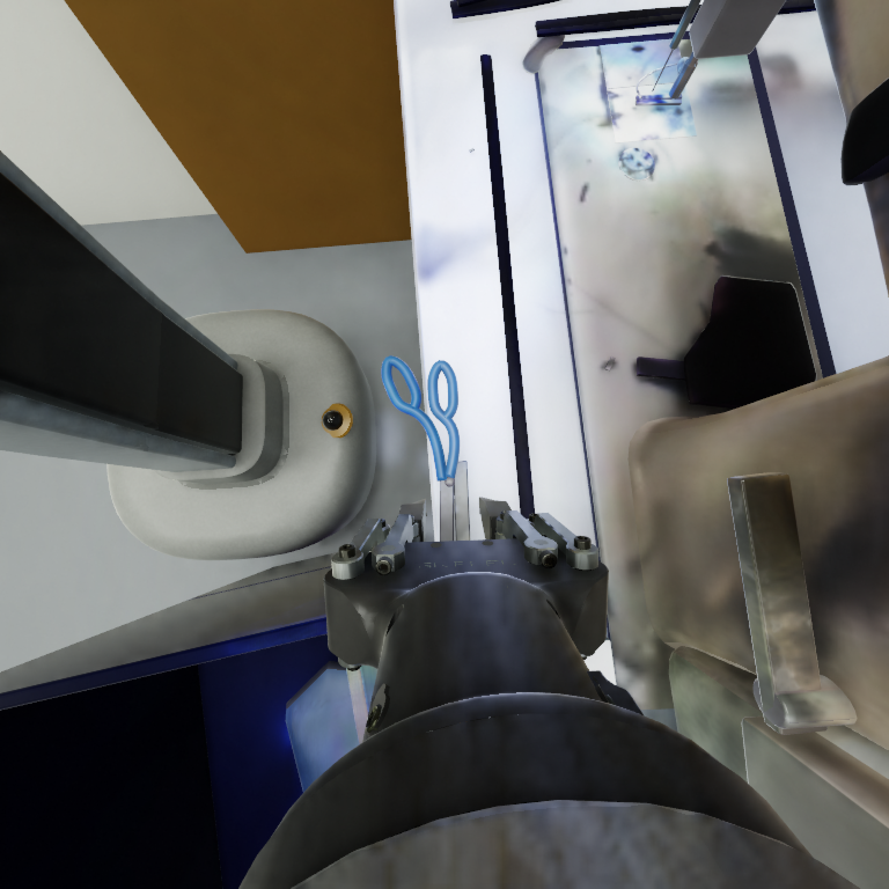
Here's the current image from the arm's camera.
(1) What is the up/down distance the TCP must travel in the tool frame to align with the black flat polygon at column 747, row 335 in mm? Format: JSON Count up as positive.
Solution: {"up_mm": 113}
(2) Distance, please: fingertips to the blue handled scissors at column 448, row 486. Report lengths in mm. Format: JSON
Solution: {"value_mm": 17}
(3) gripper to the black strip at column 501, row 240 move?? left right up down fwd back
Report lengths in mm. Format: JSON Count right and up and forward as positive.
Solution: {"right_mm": 42, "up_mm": 191, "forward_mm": 69}
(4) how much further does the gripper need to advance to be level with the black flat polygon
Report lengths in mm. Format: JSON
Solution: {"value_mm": 33}
